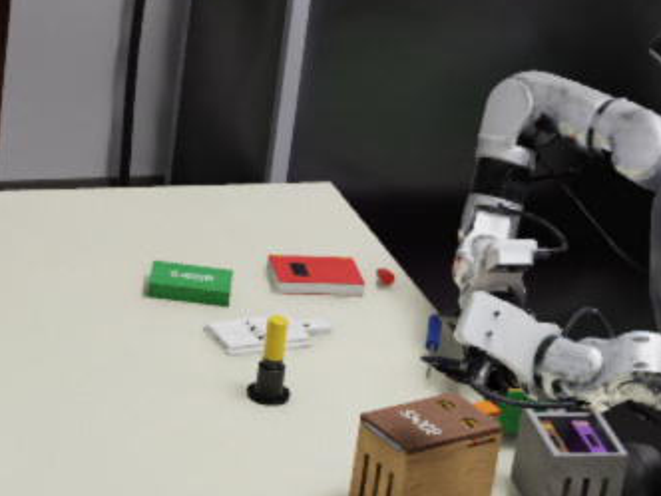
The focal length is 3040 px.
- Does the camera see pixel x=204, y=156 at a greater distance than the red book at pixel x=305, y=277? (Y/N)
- Y
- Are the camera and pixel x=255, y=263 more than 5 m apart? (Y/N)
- N
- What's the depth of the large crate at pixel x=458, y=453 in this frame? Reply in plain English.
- The camera is separated from the large crate at pixel x=458, y=453 by 2.85 m.
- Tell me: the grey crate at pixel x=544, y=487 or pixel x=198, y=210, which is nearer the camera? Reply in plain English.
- Of the grey crate at pixel x=544, y=487 and pixel x=198, y=210, nearest the camera position is the grey crate at pixel x=544, y=487.
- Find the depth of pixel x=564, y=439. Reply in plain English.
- The depth at pixel x=564, y=439 is 2.97 m.
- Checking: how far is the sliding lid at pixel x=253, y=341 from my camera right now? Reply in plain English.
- The sliding lid at pixel x=253, y=341 appears at a camera distance of 3.17 m.
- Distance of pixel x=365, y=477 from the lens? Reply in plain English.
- From the look of it, pixel x=365, y=477 is 2.88 m from the camera.
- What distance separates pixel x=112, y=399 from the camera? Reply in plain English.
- The camera sees pixel x=112, y=399 at a depth of 3.03 m.
